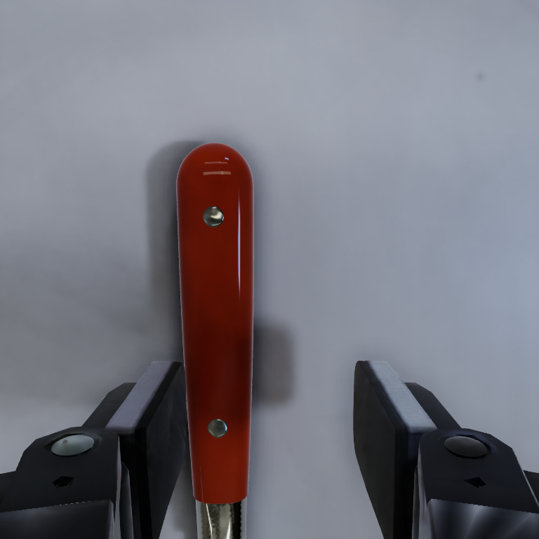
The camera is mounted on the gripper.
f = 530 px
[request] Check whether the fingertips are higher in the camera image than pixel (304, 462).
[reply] Yep
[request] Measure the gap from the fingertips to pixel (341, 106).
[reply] Approximately 2.9 inches
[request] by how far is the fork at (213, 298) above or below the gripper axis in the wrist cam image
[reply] Up 0.9 inches
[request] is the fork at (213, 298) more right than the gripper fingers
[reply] Nope
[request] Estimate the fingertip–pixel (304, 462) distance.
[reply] Approximately 1.3 inches
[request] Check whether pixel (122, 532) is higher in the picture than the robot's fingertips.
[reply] Nope
